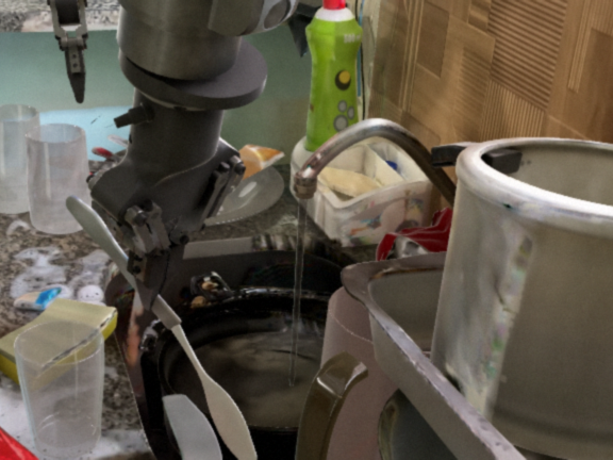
distance camera the green detergent bottle at pixel x=332, y=49
Answer: Around 1.25 m
If you stretched a string from the green detergent bottle at pixel x=332, y=49 straight to the translucent drinking cup at pixel x=56, y=427, how long would it be?
Answer: Around 0.63 m
Who's farther from the camera here, the long utensil at pixel x=230, y=434 or the translucent drinking cup at pixel x=56, y=427?
Answer: The translucent drinking cup
